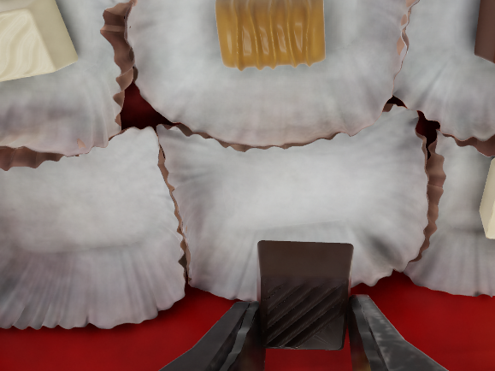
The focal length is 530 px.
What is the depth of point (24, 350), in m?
0.18
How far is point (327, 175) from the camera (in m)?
0.19
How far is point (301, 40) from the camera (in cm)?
15.0
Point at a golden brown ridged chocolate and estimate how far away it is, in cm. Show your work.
Pixel: (297, 40)
Edges: (218, 35), (324, 28)
Size in pixels = √((324 − 218)² + (35 − 28)²) = 106 px
True size ≈ 3.0 cm
Distance from the camera = focal length × true size / size in pixels = 530 × 3.0 / 106 = 15.0 cm
